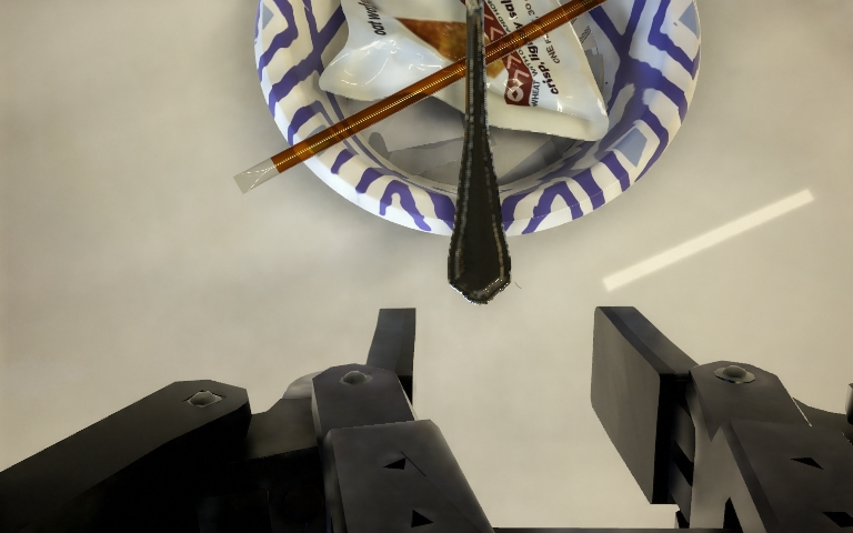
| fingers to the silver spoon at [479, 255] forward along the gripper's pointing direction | 0.066 m. |
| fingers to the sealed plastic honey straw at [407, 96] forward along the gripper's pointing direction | 0.095 m. |
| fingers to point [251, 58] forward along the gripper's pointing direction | 0.150 m. |
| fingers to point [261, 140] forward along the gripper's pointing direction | 0.134 m. |
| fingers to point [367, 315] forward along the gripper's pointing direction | 0.102 m. |
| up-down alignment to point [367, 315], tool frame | 0.025 m down. |
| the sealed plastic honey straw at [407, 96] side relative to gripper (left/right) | Left. |
